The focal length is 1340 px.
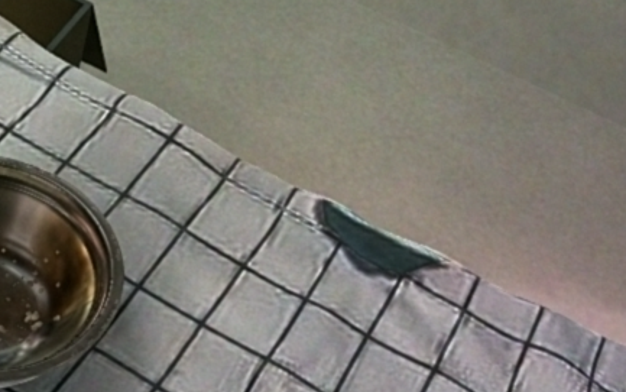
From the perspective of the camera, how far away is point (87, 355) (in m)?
0.653

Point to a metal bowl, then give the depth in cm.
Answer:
[44,259], 66.3 cm

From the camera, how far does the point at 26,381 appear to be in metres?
0.609

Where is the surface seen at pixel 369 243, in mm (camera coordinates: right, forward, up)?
(31, 747, -26)

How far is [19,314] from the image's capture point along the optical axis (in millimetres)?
648

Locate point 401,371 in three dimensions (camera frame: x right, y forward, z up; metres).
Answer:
(0.044, 0.700, -0.090)

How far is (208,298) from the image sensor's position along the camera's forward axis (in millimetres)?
696

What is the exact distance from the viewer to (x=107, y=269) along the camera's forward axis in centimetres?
63.6

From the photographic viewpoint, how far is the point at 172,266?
70.3 cm

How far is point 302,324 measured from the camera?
70.0cm

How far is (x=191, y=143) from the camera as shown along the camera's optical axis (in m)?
0.755
